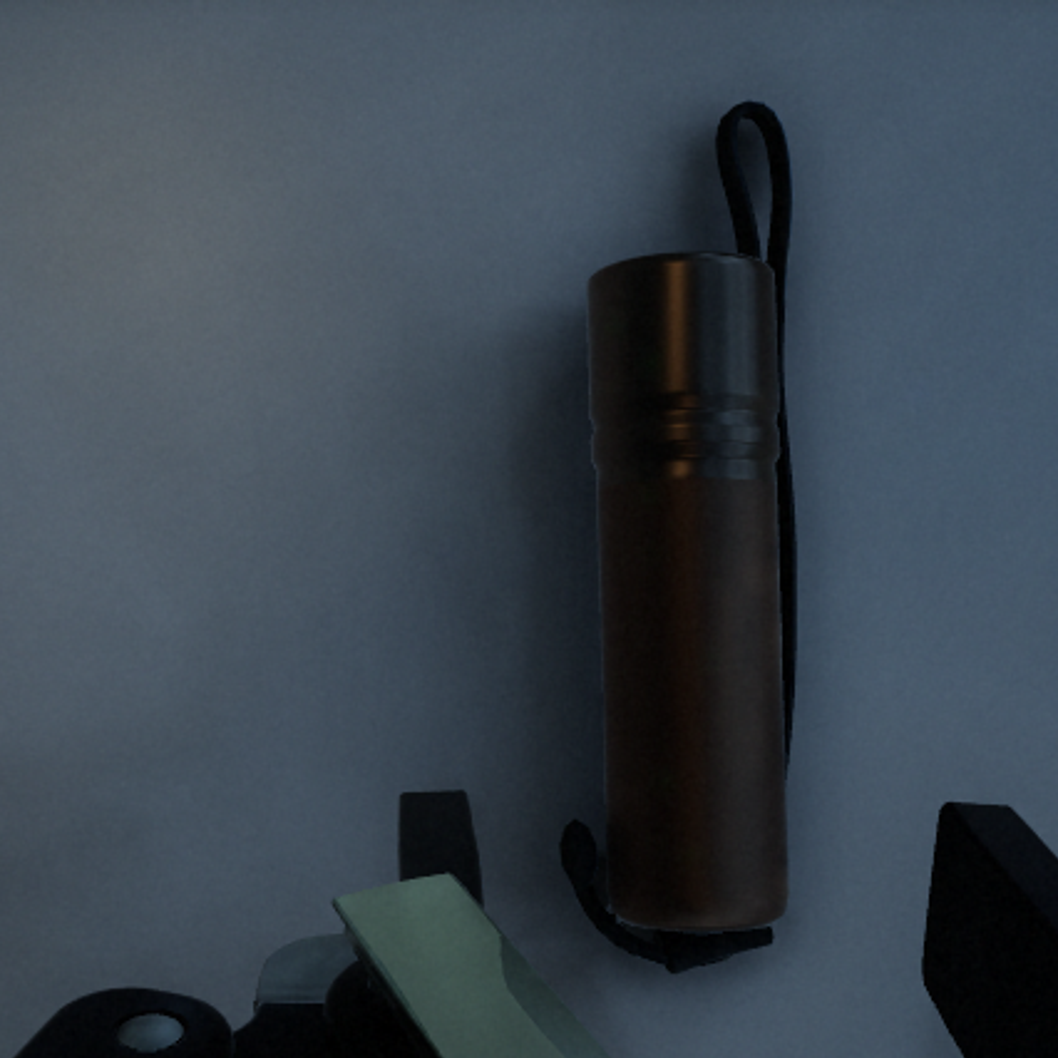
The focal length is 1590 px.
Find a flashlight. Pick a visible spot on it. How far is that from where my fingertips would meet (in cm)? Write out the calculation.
Where the fingertips would meet: at (697, 875), depth: about 16.9 cm
Flashlight: at (701, 810), depth: about 20.9 cm
Ahead = object depth - fingertip depth = 20.9 - 16.9 = 4.0 cm
Right of the fingertips: about 0.8 cm
Down from the fingertips: about 0.0 cm
Straight-line distance = sqrt(ahead^2 + right^2 + down^2) = sqrt(4.0^2 + 0.8^2 + 0.0^2) = 4.1 cm
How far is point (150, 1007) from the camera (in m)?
0.117
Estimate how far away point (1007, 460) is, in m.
0.239
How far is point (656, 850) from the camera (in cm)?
21.1
